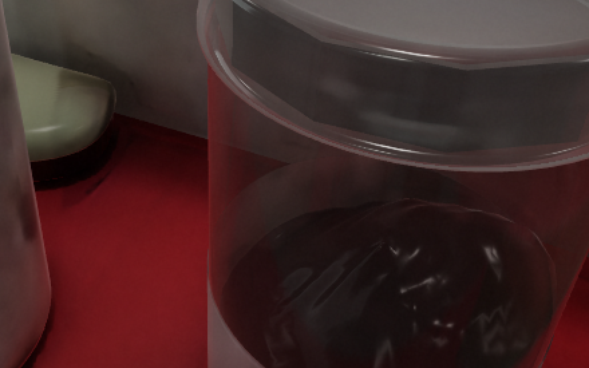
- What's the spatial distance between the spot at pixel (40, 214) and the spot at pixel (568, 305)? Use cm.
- Approximately 19.0 centimetres.
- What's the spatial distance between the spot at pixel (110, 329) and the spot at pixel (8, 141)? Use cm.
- Approximately 8.5 centimetres.
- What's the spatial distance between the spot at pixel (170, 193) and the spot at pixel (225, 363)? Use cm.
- Approximately 11.8 centimetres.
